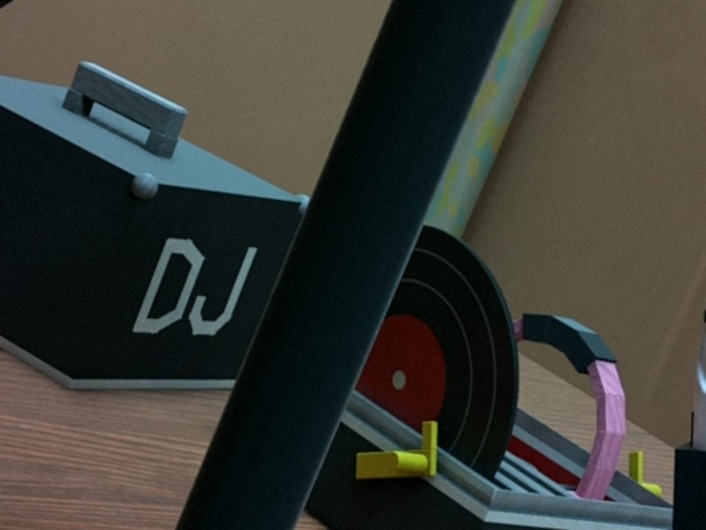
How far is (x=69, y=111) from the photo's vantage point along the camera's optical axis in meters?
1.115

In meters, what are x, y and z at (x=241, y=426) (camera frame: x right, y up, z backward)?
(-0.024, -0.035, -0.474)

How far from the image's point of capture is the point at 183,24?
1.398 meters

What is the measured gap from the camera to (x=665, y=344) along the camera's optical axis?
144.9 centimetres

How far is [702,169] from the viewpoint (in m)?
1.450

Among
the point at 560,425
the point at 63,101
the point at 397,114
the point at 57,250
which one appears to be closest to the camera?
the point at 397,114

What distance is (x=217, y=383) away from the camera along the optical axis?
112.8cm

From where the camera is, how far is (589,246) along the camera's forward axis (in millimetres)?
1512

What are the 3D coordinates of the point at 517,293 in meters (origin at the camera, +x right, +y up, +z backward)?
(0.118, -0.020, -1.555)

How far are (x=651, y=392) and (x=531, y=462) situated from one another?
0.398 m

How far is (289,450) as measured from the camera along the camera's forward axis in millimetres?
473

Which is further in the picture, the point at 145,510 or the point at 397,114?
the point at 145,510

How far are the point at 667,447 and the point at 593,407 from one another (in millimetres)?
61

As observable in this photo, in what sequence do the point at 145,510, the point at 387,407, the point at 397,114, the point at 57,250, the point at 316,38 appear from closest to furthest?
the point at 397,114, the point at 145,510, the point at 387,407, the point at 57,250, the point at 316,38

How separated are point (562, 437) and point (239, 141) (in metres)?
0.471

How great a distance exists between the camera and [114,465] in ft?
3.092

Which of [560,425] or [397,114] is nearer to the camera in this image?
[397,114]

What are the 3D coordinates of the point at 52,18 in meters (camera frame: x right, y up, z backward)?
(-0.185, 0.152, -1.338)

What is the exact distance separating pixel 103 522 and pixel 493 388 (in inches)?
6.91

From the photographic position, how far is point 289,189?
1502 millimetres

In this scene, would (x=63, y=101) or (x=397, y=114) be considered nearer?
(x=397, y=114)

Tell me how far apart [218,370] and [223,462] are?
0.649 metres

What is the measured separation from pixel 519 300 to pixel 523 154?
0.107 meters
